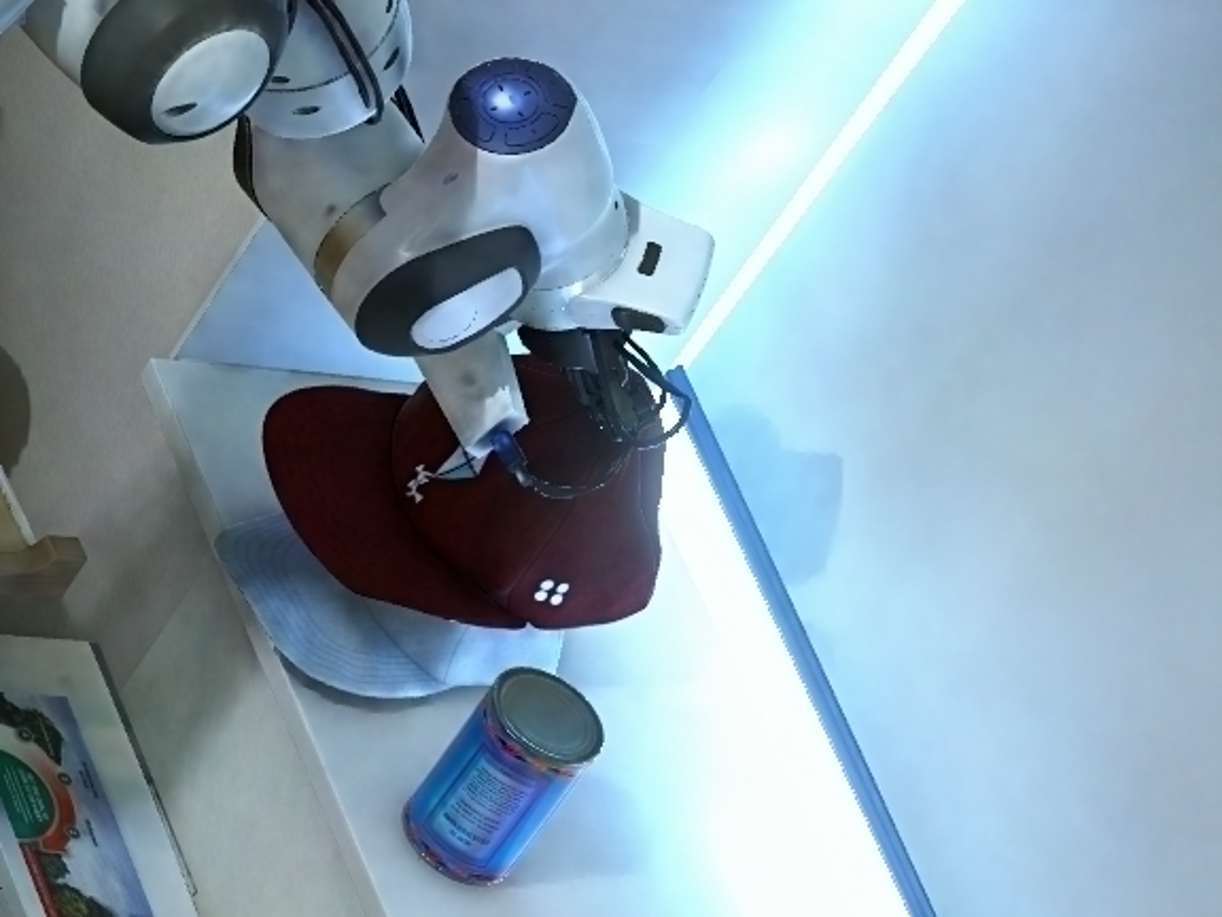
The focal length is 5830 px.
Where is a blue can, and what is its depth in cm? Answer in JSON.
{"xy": [444, 818], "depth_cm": 340.9}
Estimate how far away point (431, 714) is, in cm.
352.7
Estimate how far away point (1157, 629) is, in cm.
342.9
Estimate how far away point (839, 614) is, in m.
3.67
